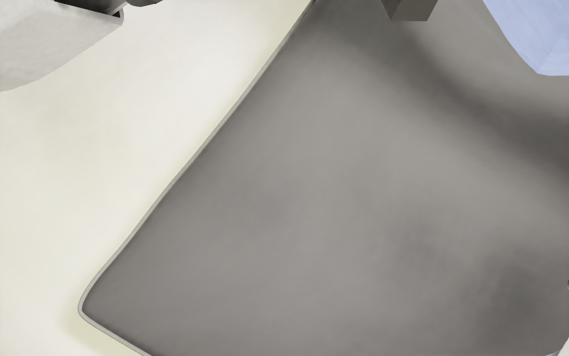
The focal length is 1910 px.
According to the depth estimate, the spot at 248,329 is one hundred thirty-eight centimetres from the camera.
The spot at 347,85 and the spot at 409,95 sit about five centimetres from each other.
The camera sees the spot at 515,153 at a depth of one hundred thirty-seven centimetres.
